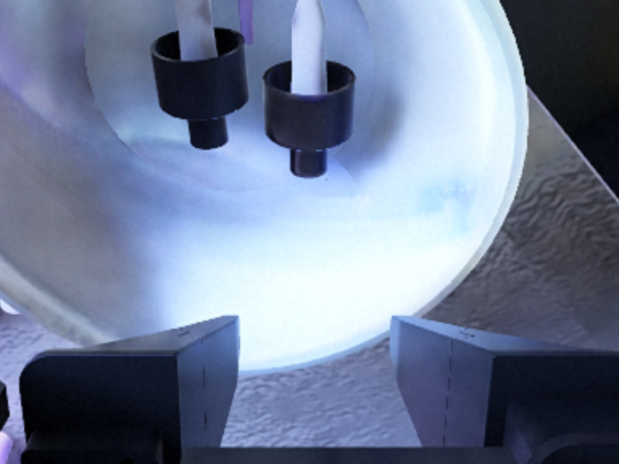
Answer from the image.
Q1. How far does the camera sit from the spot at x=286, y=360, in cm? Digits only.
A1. 24.9

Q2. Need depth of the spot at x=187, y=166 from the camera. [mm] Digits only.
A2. 287

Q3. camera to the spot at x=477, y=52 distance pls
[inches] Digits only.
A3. 7.9

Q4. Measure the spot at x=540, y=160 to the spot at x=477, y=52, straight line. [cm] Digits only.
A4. 10.3

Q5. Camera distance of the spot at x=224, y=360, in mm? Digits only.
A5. 179

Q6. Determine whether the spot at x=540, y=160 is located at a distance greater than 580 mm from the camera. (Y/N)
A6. N

